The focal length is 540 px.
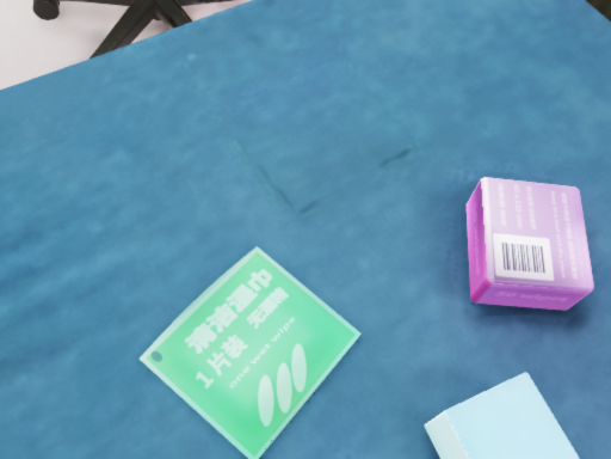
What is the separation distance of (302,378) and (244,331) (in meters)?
0.044

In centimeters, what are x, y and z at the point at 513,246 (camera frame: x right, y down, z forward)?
(12.2, 1.0, 31.9)

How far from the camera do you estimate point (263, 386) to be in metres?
0.309

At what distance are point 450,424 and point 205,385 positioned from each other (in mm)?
136

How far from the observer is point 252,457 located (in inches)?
11.61

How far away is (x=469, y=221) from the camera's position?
1.173 ft

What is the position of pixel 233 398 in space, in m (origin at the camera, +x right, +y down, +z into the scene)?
(-0.041, 0.095, 0.306)

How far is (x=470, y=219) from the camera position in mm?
355

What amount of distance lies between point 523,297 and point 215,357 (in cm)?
18.5

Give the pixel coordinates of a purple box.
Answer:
(511,255)

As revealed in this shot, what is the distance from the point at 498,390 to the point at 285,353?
118mm

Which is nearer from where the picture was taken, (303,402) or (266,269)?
(303,402)

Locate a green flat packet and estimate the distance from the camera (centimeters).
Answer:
(240,357), 31.7 centimeters

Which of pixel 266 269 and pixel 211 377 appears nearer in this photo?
pixel 211 377

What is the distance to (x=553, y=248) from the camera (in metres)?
0.319

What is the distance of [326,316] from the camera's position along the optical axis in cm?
33.3

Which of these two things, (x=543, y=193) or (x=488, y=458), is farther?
(x=543, y=193)

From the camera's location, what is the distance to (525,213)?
1.081 feet

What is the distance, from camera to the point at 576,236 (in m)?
0.323
